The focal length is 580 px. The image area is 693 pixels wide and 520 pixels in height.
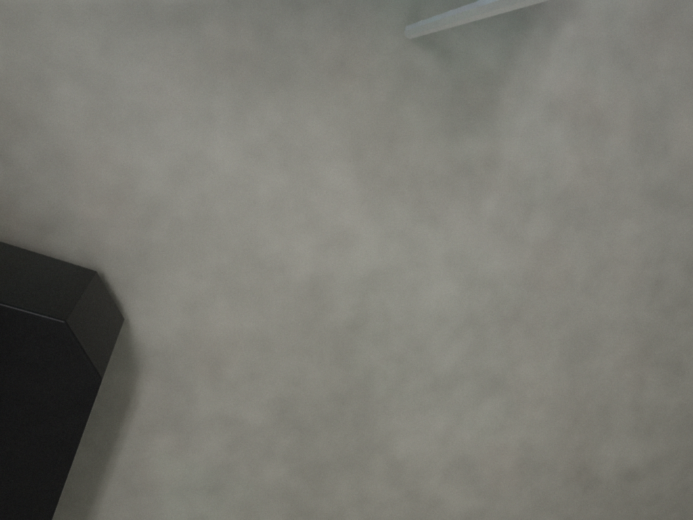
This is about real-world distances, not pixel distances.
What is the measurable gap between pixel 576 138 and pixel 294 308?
58.9 centimetres

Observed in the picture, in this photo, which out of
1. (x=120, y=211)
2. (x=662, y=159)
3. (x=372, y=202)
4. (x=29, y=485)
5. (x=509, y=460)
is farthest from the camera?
(x=509, y=460)

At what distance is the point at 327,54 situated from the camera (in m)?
0.912

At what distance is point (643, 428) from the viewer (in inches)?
49.93

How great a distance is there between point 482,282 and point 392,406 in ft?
0.955

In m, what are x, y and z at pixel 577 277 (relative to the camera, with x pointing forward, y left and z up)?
(1.127, -0.447, -0.035)

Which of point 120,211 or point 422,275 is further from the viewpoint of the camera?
point 422,275

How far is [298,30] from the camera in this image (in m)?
0.892

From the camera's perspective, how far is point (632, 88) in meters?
1.046

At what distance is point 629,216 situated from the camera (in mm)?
1116

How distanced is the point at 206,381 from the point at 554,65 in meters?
0.811

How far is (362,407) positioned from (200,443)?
0.299 meters

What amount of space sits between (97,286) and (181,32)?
0.393m

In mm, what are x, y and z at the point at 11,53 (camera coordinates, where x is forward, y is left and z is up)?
(815, 469, 288)

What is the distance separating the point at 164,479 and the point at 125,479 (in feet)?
0.217

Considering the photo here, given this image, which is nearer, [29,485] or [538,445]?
[29,485]

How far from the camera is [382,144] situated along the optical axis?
97.0 centimetres

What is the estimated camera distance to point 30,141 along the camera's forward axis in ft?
2.787

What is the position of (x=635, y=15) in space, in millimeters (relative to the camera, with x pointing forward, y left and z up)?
(1010, -501, 424)

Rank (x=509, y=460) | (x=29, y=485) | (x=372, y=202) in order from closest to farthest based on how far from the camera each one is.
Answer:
1. (x=29, y=485)
2. (x=372, y=202)
3. (x=509, y=460)

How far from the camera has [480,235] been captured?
105.5cm

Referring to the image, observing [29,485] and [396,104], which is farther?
[396,104]

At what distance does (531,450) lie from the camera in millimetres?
1214
